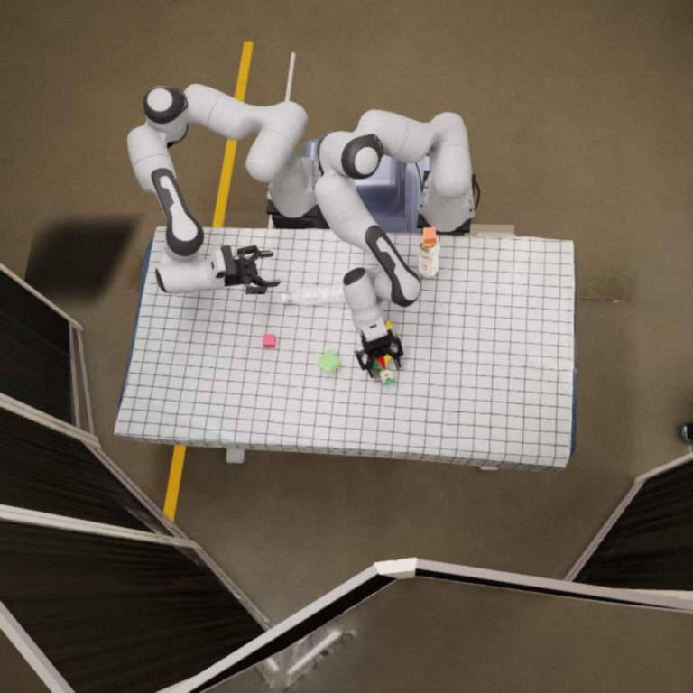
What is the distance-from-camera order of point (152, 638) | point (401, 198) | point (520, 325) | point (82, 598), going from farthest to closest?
point (401, 198), point (520, 325), point (152, 638), point (82, 598)

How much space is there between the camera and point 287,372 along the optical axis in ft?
7.505

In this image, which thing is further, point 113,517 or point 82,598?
point 113,517

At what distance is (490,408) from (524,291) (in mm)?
389

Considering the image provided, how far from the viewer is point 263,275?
7.855 ft

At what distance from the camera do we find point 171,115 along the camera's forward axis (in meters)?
2.045

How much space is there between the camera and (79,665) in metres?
1.228

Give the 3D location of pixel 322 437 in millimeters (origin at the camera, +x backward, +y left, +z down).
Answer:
(-2216, 72, 272)

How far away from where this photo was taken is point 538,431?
216.4cm

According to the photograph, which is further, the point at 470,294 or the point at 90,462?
the point at 90,462

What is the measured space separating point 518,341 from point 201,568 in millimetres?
1353

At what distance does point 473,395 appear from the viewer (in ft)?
7.264

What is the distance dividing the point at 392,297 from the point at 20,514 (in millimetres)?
1068

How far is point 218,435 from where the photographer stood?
7.368 ft

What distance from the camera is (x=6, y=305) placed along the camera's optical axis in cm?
254.6

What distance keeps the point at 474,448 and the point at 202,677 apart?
1.242m

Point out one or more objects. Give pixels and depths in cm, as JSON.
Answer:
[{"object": "white drink bottle", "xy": [429, 254], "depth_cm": 217.7}, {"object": "clear plastic bottle", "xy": [321, 297], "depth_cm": 229.7}, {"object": "folding screen", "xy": [70, 532], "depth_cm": 176.4}]

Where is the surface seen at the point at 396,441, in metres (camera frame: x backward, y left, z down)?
(-2.192, -0.149, 0.282)
